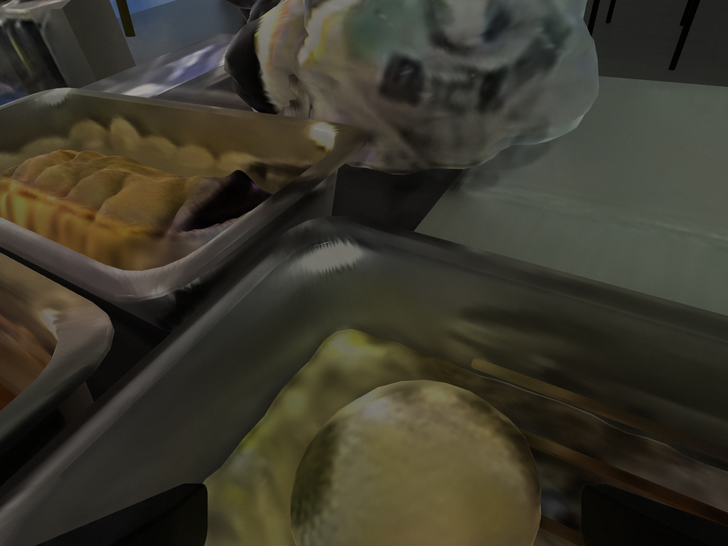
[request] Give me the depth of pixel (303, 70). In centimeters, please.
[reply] Pixel (303, 70) is at a depth of 27.5 cm.
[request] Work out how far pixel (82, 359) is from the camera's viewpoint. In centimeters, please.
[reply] Pixel (82, 359) is at a depth of 14.9 cm.
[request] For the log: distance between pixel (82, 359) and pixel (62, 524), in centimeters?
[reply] The actual distance between pixel (82, 359) and pixel (62, 524) is close to 5.4 cm.
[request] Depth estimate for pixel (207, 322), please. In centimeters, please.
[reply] The z-distance from the camera to pixel (207, 322) is 14.6 cm.
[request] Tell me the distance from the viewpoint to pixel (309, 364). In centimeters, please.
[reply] The distance from the camera to pixel (309, 364) comes out to 18.2 cm.
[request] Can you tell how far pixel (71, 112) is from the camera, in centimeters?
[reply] The camera sees pixel (71, 112) at a depth of 37.9 cm.
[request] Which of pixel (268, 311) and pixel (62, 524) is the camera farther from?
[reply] In this photo, of pixel (268, 311) and pixel (62, 524), the more distant one is pixel (268, 311).
